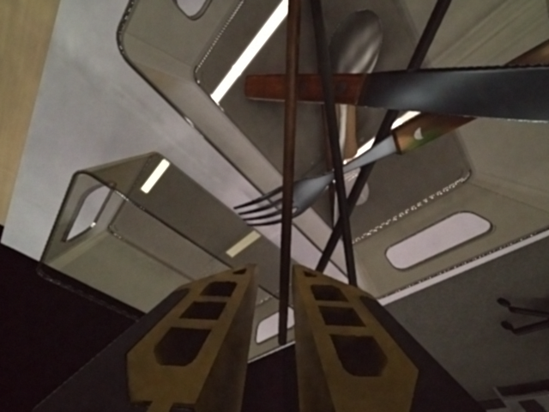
> Work out how far the fork @ (x=425, y=127) is from the camera's viewpoint.
[A] 8 cm [B] 5 cm
[A]
> How far does the brown wooden chopstick @ (x=283, y=289) lie from the point of view of this shot?
[A] 16 cm [B] 9 cm
[B]
> Depth to the black chopstick @ (x=335, y=154), please.
[A] 9 cm [B] 19 cm [C] 37 cm
[A]
> Check whether the distance from the camera to the spot at (x=352, y=191) is below 30 cm.
[A] Yes [B] No
[A]
> Please compute the straight-line distance between the spot at (x=24, y=134) and the knife @ (x=482, y=85).
[A] 61 cm [B] 40 cm
[B]
